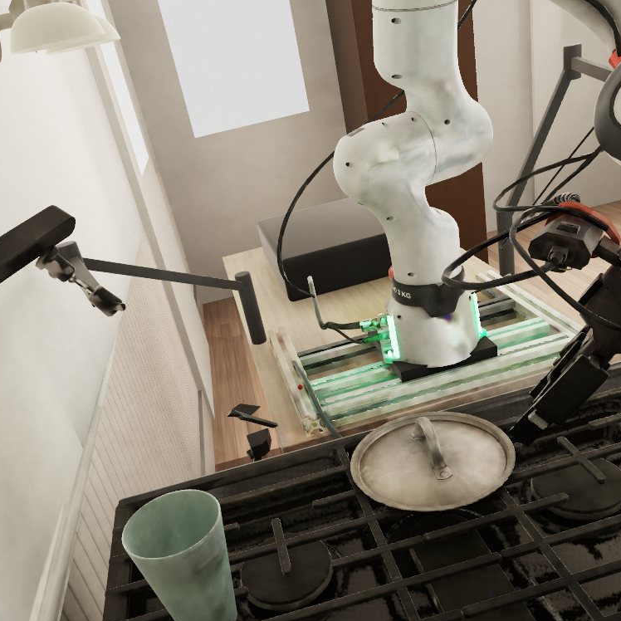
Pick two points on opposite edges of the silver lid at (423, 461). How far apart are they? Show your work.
Physical size ≈ 19.4 cm
Opposite edges: (351, 461), (515, 461)
Size in pixels = 515 - 351 = 164 px
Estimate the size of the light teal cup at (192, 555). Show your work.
Physical size ≈ 14.1 cm
Opposite edges: (153, 499), (236, 619)
Size in pixels = √((236 - 153)² + (619 - 499)²) = 146 px
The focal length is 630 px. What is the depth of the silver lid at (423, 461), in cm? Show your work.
Distance = focal length × physical size / size in pixels = 630 × 19.4 / 164 = 74.5 cm
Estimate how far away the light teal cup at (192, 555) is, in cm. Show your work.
Distance = focal length × physical size / size in pixels = 630 × 14.1 / 146 = 60.8 cm
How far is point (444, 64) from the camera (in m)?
0.83
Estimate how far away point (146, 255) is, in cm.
229.4
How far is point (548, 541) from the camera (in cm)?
62.7
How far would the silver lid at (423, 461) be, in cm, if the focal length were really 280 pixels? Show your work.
Distance = focal length × physical size / size in pixels = 280 × 19.4 / 164 = 33.1 cm
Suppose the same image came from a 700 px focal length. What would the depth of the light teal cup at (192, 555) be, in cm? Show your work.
Distance = focal length × physical size / size in pixels = 700 × 14.1 / 146 = 67.6 cm
